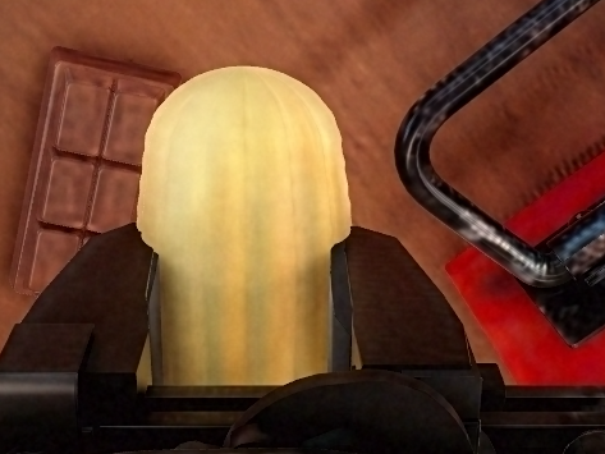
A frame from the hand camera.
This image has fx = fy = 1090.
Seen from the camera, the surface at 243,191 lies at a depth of 15.8 centimeters.
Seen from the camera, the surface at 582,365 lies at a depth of 24.3 centimeters.
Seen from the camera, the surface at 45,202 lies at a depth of 27.4 centimeters.
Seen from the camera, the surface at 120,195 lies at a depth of 27.6 centimeters.
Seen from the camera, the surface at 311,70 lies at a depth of 28.1 centimeters.
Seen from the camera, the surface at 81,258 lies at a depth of 16.1 centimeters.
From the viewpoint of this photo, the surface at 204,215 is 15.9 centimeters away.
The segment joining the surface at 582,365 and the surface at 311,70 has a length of 10.0 centimeters.
